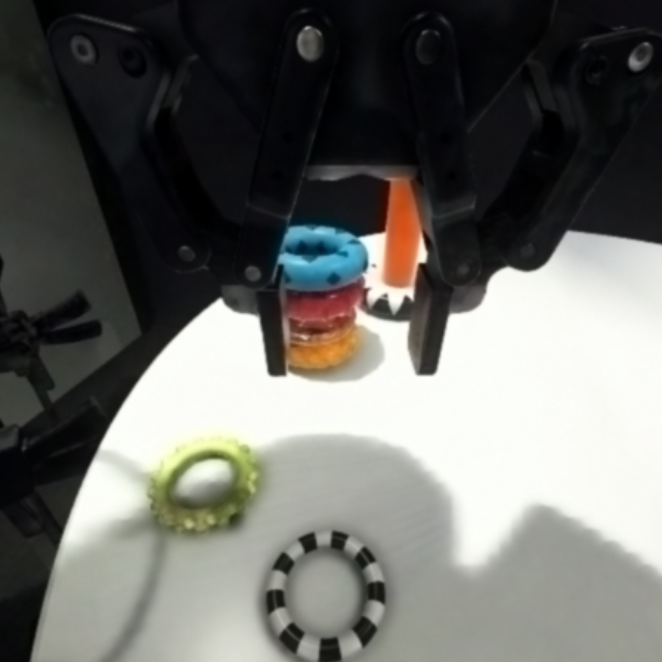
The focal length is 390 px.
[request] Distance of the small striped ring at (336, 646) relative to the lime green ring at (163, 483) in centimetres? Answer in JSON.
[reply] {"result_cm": 13.4}
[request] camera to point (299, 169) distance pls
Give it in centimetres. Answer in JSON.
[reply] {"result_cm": 9.7}
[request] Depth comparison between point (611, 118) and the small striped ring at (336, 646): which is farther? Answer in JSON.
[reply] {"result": "small striped ring at (336, 646)"}
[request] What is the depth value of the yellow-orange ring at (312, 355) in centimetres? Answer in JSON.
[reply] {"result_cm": 33.3}
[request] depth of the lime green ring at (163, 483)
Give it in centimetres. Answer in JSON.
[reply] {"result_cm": 23.6}
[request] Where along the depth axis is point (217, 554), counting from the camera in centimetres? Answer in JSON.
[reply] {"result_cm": 21.0}
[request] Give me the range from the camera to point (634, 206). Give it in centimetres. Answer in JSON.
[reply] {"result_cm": 125.0}
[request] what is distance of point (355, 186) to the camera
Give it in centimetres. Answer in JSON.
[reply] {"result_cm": 151.3}
